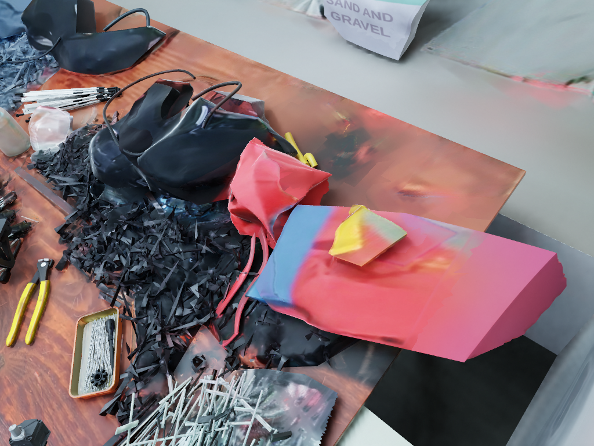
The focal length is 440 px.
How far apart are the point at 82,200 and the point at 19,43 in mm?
781

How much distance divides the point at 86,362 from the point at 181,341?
165 millimetres

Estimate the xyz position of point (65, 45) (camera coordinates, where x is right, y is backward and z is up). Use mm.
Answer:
(-630, -1212, 483)

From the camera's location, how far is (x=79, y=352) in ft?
2.409

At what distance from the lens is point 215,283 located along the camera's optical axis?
734mm

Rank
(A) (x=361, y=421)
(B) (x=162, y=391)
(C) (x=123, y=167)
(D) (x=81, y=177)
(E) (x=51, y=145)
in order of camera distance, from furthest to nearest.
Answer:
(E) (x=51, y=145) > (D) (x=81, y=177) > (C) (x=123, y=167) > (B) (x=162, y=391) > (A) (x=361, y=421)

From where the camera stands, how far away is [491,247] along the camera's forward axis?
652 millimetres

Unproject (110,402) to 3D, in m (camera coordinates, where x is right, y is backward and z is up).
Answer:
(-0.279, -0.665, -0.268)

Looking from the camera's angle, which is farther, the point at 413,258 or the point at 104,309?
the point at 104,309

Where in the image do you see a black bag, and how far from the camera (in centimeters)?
(57, 25), 122.5 centimeters

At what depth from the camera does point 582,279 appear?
999 mm

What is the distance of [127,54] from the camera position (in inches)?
47.58

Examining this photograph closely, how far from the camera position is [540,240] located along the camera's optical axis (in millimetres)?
1000

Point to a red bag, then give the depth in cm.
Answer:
(263, 194), 71.5 cm

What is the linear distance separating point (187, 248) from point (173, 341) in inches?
6.24

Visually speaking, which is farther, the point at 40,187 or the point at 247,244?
the point at 40,187

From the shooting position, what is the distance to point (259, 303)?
69.9 centimetres

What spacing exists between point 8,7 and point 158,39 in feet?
2.011

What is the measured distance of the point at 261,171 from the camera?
71.6 cm
